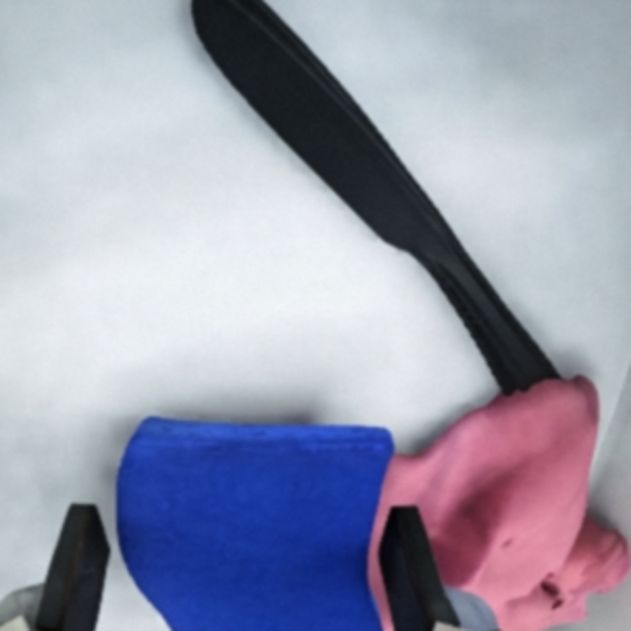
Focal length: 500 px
the black plastic knife at (259,65) → pixel (38,434) length: 9.9 cm.
pixel (298,502) → pixel (138,121) length: 8.7 cm.
pixel (128,594) → pixel (186,57) length: 17.7 cm.
pixel (507,61) → pixel (117,190) length: 8.6 cm.
sensor-to-black plastic knife at (259,65) distance: 8.2 cm.
depth of pixel (138,121): 8.3 cm.
camera-to-pixel (38,434) distance: 11.0 cm.
camera-to-pixel (117,190) distance: 8.8 cm.
